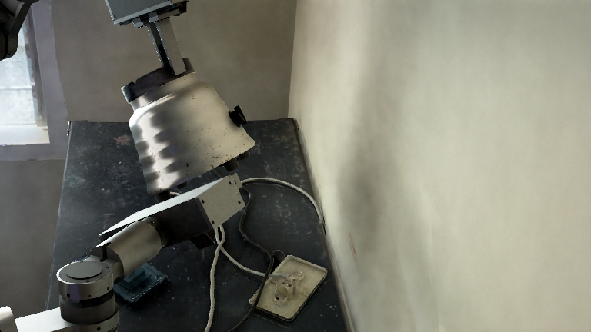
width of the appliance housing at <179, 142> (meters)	0.14
